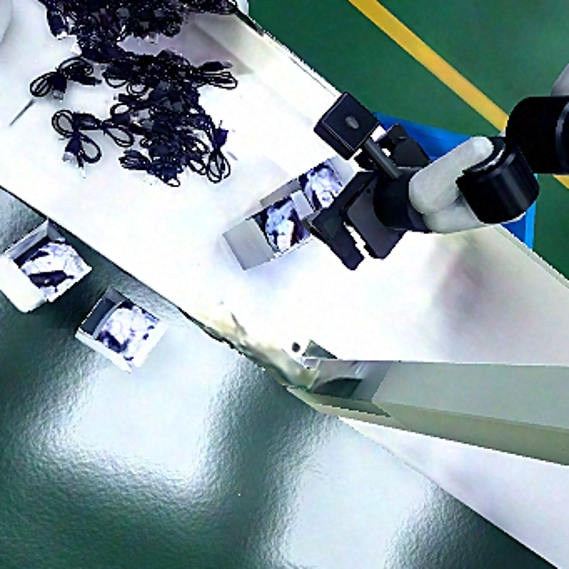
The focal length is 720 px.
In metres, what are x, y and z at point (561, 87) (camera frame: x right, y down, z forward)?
(0.226, -0.161, 0.574)

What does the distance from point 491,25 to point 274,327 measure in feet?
4.82

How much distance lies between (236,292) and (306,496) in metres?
0.28

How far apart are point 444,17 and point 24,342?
1573 mm

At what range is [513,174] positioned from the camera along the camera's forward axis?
0.55m

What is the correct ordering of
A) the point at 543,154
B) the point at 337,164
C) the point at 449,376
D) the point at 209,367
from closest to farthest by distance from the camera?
the point at 543,154, the point at 449,376, the point at 337,164, the point at 209,367

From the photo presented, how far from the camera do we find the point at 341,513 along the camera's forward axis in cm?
97.9

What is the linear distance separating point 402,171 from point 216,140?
1.270 ft

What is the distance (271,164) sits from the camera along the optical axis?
0.98 metres

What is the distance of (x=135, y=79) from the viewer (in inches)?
36.34

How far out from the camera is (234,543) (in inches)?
36.65

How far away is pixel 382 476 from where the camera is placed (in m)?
1.00

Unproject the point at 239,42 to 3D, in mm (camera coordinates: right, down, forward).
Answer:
(-62, -332, 980)

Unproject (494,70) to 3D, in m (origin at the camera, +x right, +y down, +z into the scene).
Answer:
(0.603, -0.613, 2.020)

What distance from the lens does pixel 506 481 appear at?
105.7cm

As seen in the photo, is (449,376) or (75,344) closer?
(449,376)

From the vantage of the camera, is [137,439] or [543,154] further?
[137,439]

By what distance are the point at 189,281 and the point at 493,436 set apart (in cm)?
48.4

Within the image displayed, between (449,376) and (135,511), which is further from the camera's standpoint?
(135,511)

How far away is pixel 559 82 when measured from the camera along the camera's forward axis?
1.894 ft

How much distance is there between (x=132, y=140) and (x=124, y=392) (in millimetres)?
312

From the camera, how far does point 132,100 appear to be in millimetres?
914

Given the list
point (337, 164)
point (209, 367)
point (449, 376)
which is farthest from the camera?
point (209, 367)
